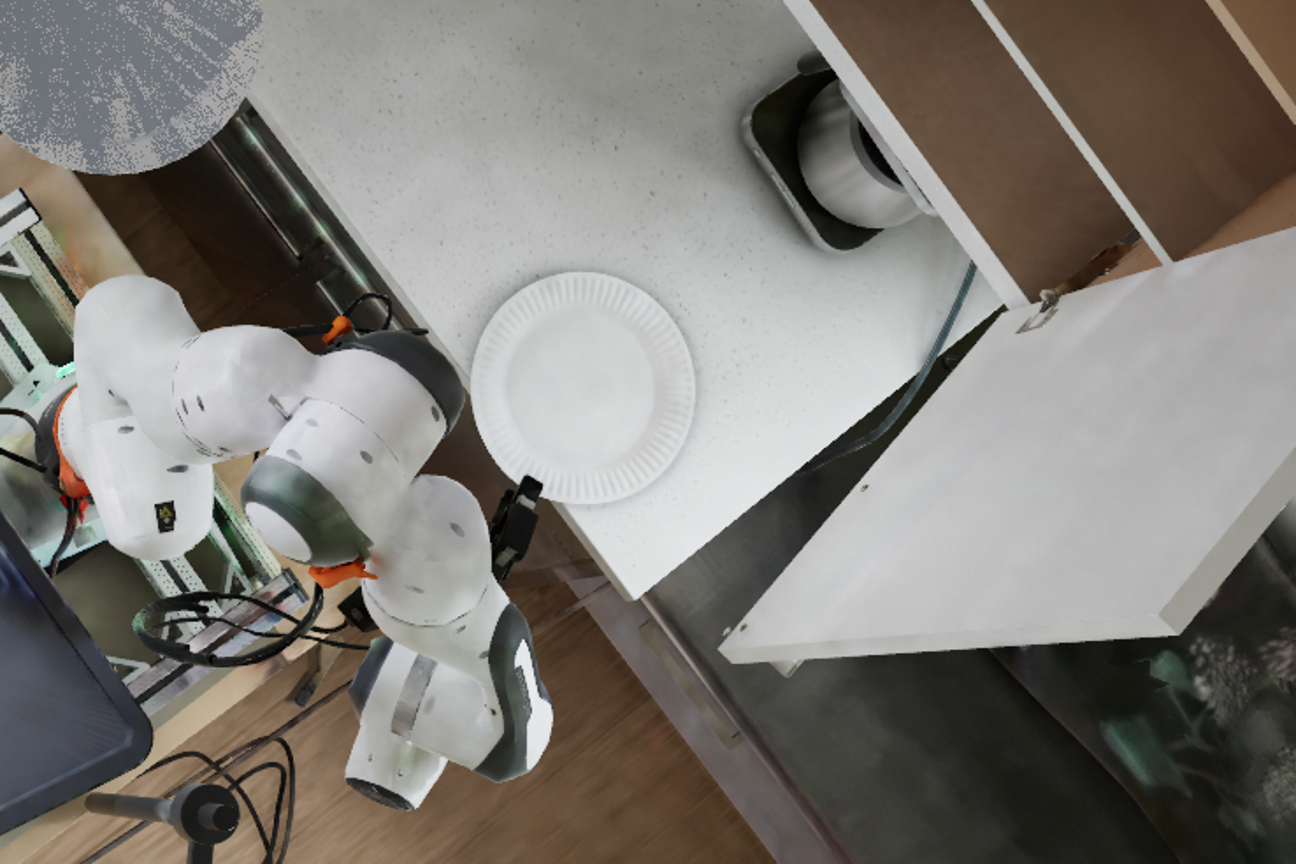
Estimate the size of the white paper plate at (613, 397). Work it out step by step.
Physical span ≈ 22.6 cm
Opposite edges: (583, 272), (583, 503)
Span in pixels = 503 − 272 = 231 px
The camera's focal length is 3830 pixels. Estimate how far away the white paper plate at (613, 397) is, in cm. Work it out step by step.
Distance from the camera = focal length × physical span / span in pixels = 3830 × 22.6 / 231 = 374.7 cm
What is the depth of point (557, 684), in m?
4.658
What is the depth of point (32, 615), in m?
3.580
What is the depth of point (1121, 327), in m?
2.941
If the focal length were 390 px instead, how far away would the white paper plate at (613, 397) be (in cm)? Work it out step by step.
Distance from the camera = focal length × physical span / span in pixels = 390 × 22.6 / 231 = 38.2 cm
